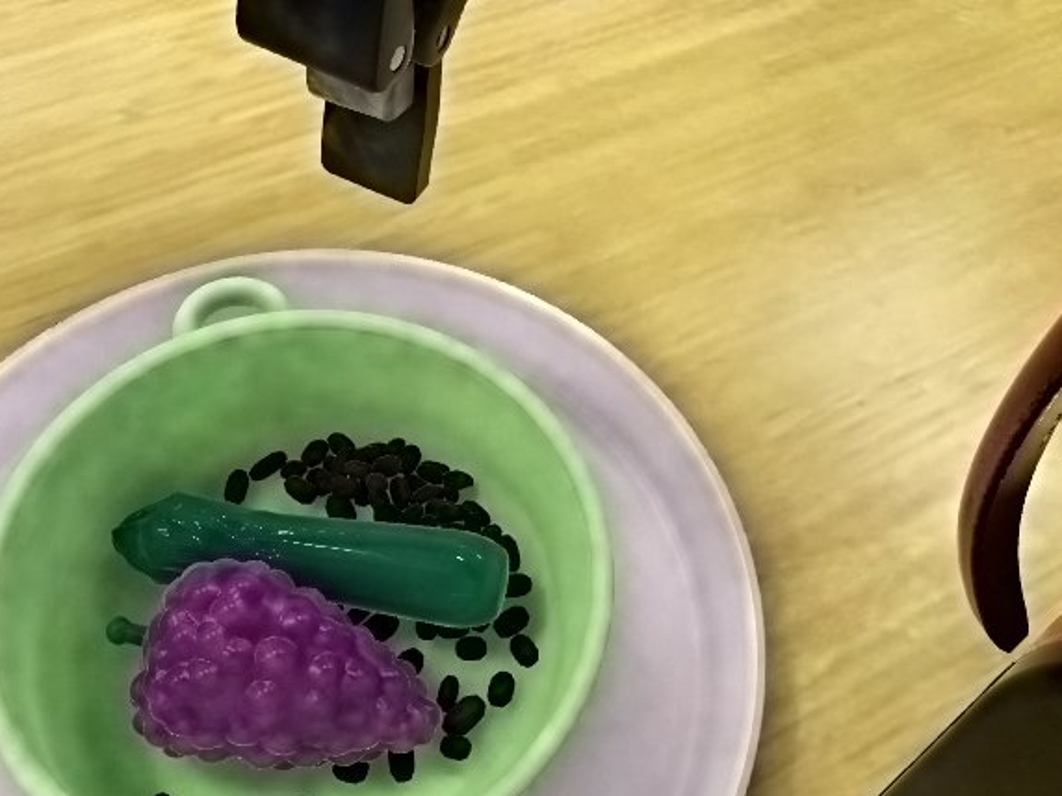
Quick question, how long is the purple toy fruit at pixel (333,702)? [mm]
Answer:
About 69 millimetres
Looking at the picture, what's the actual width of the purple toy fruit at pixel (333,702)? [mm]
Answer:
About 48 millimetres
